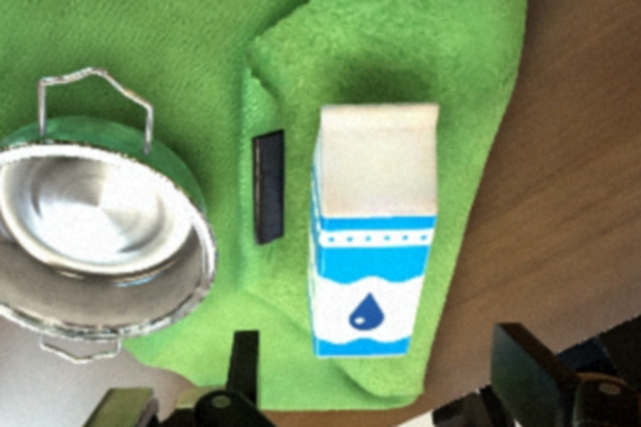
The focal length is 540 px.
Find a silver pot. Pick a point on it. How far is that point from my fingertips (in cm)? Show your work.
Where the fingertips would meet: at (371, 343), depth ≈ 17.0 cm
Silver pot: at (80, 217), depth ≈ 22.7 cm
Forward = object depth - fingertip depth = 22.7 - 17.0 = 5.7 cm
Right of the fingertips ≈ -11.3 cm
Down from the fingertips ≈ -3.9 cm
Straight-line distance = √(forward² + right² + down²) = √(5.7² + (-11.3)² + (-3.9)²) = 13.2 cm
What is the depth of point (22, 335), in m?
0.29
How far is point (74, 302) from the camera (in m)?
0.24
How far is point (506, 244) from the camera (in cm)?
24.5
